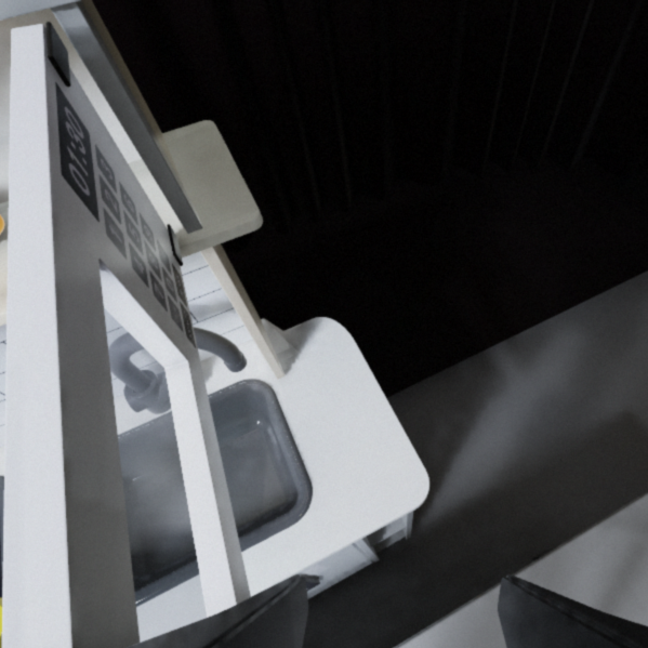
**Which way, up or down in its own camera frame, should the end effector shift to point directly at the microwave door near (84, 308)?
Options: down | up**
up

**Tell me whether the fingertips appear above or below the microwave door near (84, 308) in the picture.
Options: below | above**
below

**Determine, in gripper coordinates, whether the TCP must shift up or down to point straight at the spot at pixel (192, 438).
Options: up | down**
down

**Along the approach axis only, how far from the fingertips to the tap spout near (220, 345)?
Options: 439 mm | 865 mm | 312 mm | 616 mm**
312 mm

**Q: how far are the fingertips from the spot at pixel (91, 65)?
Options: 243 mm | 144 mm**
243 mm

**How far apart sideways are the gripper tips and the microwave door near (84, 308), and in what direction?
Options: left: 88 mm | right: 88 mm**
left: 88 mm

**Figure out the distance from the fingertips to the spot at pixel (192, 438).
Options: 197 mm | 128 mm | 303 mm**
128 mm

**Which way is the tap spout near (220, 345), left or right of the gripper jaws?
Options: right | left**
left

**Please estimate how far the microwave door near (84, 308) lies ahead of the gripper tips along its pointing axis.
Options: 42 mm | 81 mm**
42 mm

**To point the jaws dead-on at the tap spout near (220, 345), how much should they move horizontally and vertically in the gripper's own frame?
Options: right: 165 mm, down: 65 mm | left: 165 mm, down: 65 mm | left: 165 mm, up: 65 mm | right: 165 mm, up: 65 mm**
left: 165 mm, down: 65 mm

